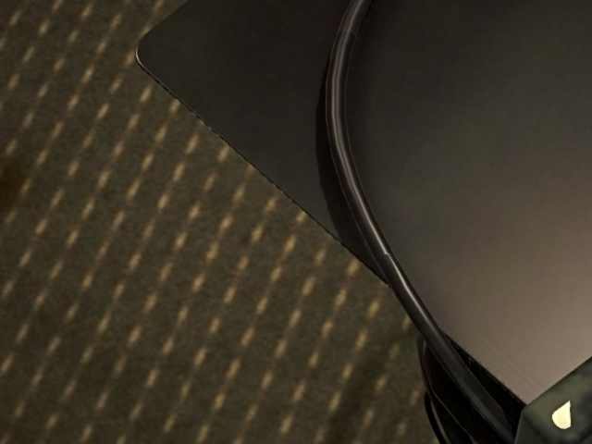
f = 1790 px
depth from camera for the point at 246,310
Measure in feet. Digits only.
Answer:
4.2
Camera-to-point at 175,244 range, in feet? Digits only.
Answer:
4.3
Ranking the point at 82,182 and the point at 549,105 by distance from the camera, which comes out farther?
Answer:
point at 82,182
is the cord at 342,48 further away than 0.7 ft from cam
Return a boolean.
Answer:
true
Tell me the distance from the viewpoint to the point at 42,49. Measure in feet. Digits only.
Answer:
4.6
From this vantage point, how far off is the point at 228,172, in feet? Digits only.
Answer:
4.4
